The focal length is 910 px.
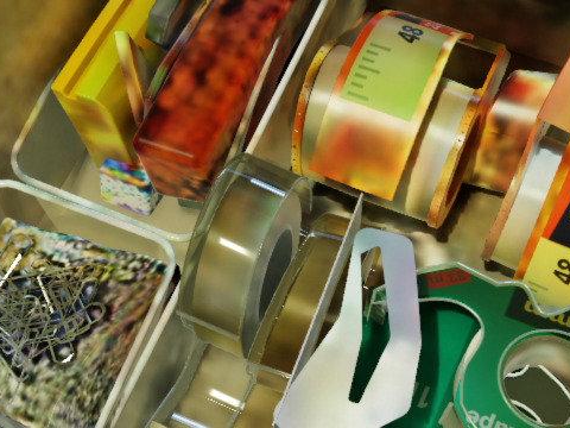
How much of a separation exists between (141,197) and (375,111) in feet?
0.334

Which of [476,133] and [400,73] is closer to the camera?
[400,73]

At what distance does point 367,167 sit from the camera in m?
0.294

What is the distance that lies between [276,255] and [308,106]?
0.051 metres

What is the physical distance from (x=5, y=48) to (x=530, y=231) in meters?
0.179

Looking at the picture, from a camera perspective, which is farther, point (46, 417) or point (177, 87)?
point (177, 87)

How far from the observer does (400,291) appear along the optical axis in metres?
0.257

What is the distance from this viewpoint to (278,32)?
331 mm

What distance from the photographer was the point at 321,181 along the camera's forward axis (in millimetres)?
322

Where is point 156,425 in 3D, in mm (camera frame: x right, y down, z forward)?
(-41, 66, 287)

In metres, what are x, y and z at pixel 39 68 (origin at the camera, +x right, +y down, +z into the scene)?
(-0.085, -0.050, 0.313)

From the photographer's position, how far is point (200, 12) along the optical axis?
0.333m

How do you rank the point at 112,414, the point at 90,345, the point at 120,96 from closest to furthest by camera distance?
the point at 112,414
the point at 90,345
the point at 120,96

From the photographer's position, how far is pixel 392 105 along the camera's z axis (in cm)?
29.2

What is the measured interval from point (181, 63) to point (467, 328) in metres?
0.132

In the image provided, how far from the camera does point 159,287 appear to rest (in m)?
0.282

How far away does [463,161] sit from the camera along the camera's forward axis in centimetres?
33.2
